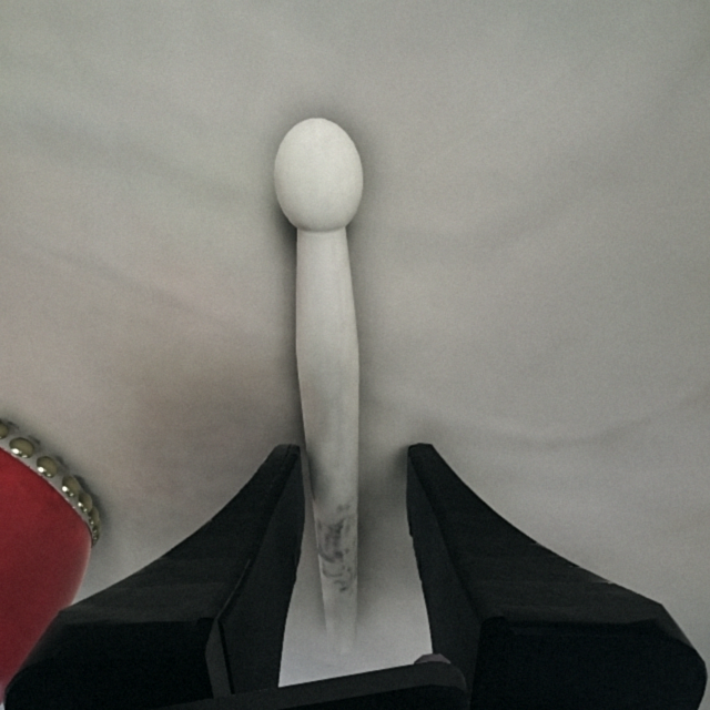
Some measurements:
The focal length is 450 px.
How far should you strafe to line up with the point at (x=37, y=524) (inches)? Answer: 5 in left.
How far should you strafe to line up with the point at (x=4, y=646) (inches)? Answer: 5 in left.
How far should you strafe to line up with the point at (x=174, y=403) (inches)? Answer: 2 in left.
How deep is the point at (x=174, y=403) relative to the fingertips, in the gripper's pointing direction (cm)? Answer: 2 cm.
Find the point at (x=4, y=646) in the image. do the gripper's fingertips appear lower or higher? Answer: Higher.
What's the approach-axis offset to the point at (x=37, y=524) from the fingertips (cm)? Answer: 3 cm.
